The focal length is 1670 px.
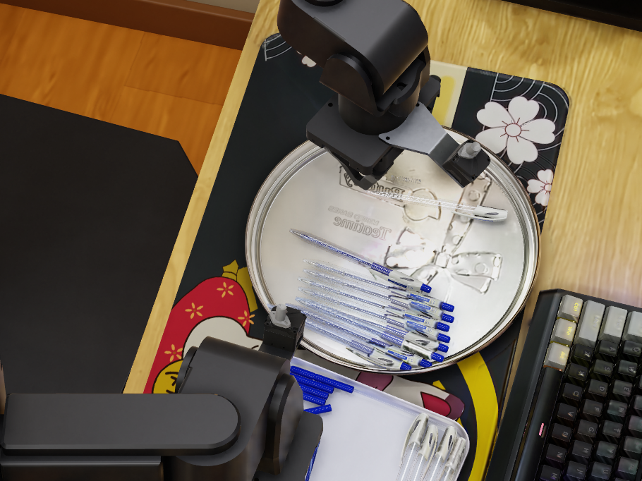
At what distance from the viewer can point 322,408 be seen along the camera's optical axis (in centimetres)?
138.7

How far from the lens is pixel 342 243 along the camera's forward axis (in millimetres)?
1473

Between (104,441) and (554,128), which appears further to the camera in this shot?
(554,128)

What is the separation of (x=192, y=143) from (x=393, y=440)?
3.692 ft

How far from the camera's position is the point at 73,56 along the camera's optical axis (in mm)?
2516

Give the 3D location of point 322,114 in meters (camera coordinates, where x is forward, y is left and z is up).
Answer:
(1.340, -0.001, 0.101)

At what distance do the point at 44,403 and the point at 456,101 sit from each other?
2.027 ft

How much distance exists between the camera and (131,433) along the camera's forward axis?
1051 millimetres

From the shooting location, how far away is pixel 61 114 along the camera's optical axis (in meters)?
2.152

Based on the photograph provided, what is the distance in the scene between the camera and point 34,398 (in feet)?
3.493

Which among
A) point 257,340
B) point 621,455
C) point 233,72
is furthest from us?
point 233,72

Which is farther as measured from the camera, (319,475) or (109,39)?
(109,39)

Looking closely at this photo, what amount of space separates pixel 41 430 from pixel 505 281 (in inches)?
20.86

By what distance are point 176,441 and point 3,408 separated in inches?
4.90

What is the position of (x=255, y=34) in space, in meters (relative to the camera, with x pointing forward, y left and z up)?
(1.596, 0.063, 0.198)

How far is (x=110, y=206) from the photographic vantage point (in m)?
2.081

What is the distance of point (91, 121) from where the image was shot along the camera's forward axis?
214.6cm
